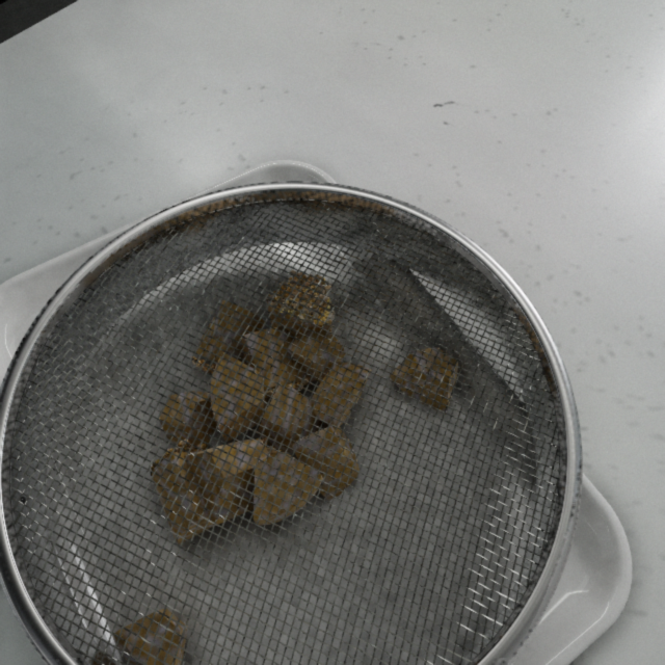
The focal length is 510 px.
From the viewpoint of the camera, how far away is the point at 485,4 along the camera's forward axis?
0.366m

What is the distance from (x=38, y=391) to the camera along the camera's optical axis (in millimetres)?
196

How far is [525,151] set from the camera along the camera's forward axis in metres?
0.304

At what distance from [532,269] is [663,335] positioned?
6.9cm

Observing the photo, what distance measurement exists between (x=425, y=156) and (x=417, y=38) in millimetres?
107

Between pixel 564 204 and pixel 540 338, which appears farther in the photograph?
pixel 564 204

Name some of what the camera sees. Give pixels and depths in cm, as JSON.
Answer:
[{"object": "silver sieve", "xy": [557, 419], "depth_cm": 17.3}]

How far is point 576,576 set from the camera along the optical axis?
0.199 meters

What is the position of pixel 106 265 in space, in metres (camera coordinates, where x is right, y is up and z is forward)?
(-0.086, 0.026, 0.195)

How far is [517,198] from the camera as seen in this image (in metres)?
0.287

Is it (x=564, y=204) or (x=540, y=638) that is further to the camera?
(x=564, y=204)

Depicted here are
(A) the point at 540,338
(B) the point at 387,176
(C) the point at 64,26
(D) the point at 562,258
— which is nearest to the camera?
(A) the point at 540,338

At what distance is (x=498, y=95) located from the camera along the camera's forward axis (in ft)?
1.065

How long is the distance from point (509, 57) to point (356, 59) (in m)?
0.102

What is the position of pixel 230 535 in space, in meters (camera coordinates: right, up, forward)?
(-0.041, -0.081, 0.204)

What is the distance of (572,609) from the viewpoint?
0.192 metres

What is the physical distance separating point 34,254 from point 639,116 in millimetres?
362

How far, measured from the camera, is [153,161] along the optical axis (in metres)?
0.295
